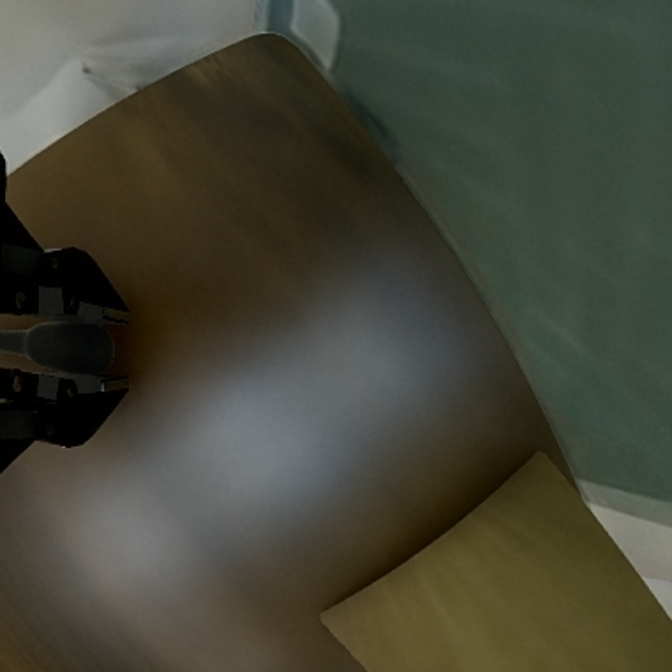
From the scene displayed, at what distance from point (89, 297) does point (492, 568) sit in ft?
0.573

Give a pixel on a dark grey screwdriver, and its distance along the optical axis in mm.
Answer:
(34,344), 131 mm

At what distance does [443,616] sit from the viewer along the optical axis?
0.397ft

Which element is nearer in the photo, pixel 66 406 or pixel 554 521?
pixel 66 406

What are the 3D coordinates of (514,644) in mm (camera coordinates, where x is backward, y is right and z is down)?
(-90, 55, 93)

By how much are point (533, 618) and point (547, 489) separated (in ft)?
0.211

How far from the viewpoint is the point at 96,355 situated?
13.4cm

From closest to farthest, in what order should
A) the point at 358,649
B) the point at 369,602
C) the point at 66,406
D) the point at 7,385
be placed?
1. the point at 7,385
2. the point at 66,406
3. the point at 358,649
4. the point at 369,602

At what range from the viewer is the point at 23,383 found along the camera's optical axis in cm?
8.5

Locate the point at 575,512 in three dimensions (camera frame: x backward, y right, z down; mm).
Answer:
(-125, 89, 68)

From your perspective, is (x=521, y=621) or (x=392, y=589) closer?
(x=521, y=621)

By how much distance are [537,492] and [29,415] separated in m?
0.188

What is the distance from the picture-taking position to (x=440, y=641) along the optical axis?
11.0 centimetres

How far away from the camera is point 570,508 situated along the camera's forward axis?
0.422ft

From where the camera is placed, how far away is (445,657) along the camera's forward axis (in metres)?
0.101

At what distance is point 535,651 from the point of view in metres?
0.083

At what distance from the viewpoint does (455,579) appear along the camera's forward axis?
13.7 cm
